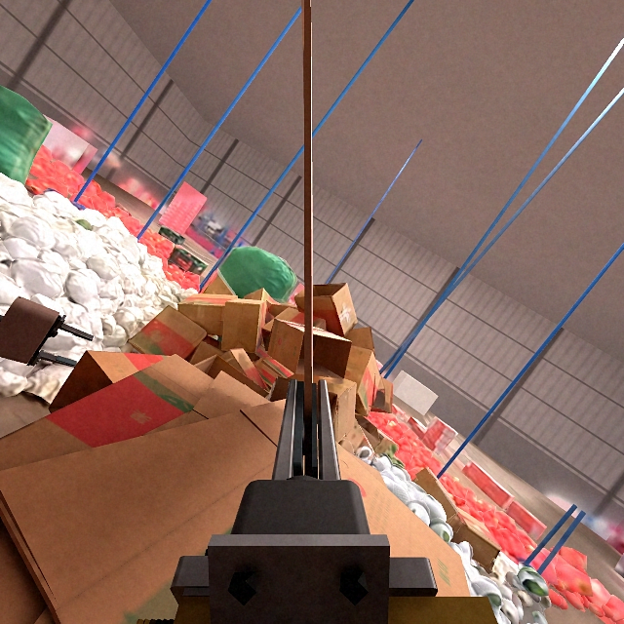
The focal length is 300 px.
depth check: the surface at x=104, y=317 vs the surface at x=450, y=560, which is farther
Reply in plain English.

As for the surface at x=104, y=317 and the surface at x=450, y=560, the farther away is the surface at x=104, y=317.

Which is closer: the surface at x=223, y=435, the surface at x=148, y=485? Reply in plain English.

When the surface at x=223, y=435 and the surface at x=148, y=485 are compared by distance to the camera, the closer is the surface at x=148, y=485.

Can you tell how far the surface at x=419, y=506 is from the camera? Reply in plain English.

The surface at x=419, y=506 has a depth from the camera of 59.2 inches.

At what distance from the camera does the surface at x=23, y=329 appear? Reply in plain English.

The z-distance from the camera to the surface at x=23, y=329 is 27.3 inches.

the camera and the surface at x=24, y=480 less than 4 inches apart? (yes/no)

No

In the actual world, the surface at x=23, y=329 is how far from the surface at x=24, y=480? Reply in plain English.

Between the surface at x=23, y=329 and the surface at x=24, y=480, the distance is 26.6 inches.

